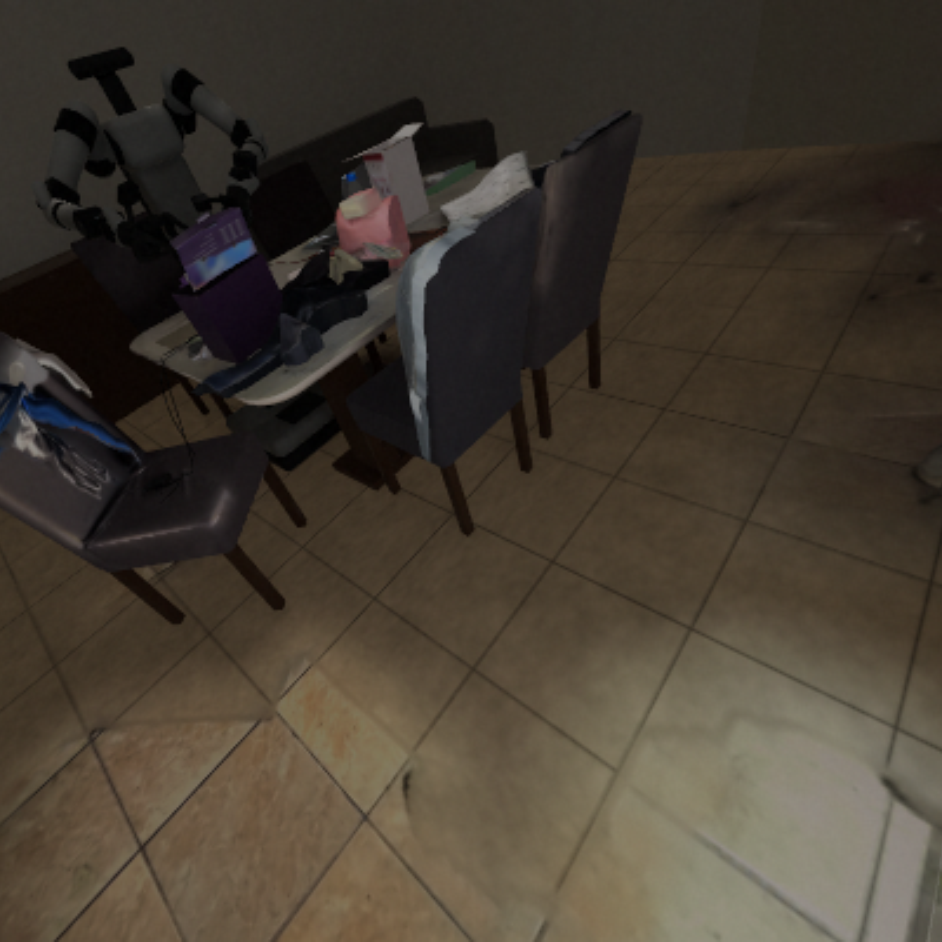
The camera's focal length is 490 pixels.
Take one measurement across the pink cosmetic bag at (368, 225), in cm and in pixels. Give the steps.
Actual span ≈ 21.4 cm
Edges: (337, 232), (402, 218)
Span in pixels = √((402 - 337)² + (232 - 218)²) = 66 px
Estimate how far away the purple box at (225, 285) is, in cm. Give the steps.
Actual span ≈ 24.0 cm
Edges: (181, 308), (268, 264)
Span in pixels = √((268 - 181)² + (308 - 264)²) = 97 px
Depth = focal length · actual span / span in pixels = 490 · 24.0 / 97 = 121.2 cm
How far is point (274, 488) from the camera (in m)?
1.756
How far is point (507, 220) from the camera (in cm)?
106.1
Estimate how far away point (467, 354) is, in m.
1.230
